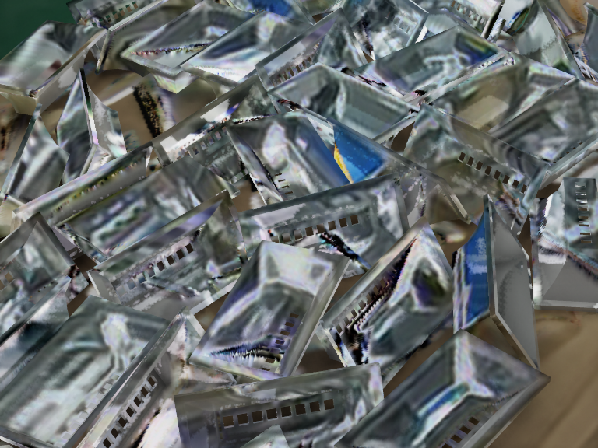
Weighing the reflector at pixel (x=290, y=268) against the spot at (x=411, y=398) for camera distance, the nearer is the spot at (x=411, y=398).
A straight line from the spot at (x=22, y=330) to the reflector at pixel (x=290, y=268) would be 95 mm long.
From the spot at (x=143, y=393) to the spot at (x=188, y=254) it is 67 mm.
As the crow flies, the spot at (x=411, y=398) to the spot at (x=107, y=302) is 111 mm.
In this image, the depth of the spot at (x=107, y=302) is roughly 367 mm.
The spot at (x=66, y=215) and the spot at (x=490, y=114) sit about 191 mm from each other.
